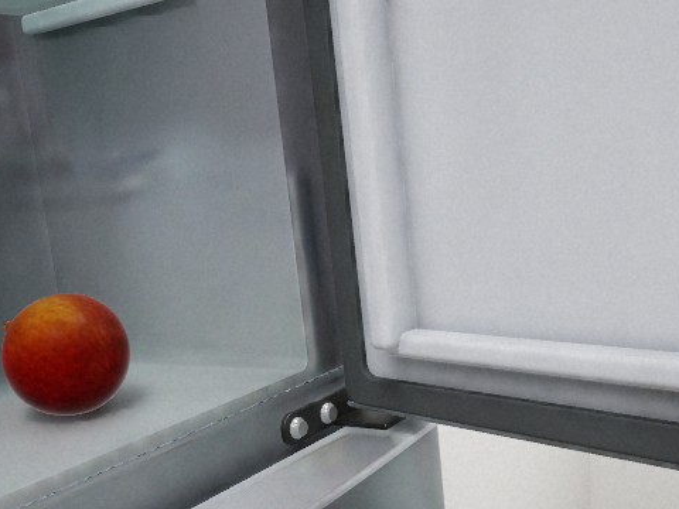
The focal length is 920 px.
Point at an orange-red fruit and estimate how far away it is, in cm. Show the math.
Pixel: (82, 364)
Opposite edges: (1, 354), (130, 354)
Apparent size = 130 − 1 = 129 px
True size ≈ 7.0 cm
Depth = focal length × true size / apparent size = 920 × 7.0 / 129 = 49.9 cm
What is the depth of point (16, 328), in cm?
50.5
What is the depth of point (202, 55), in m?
0.582
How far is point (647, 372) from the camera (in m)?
0.414
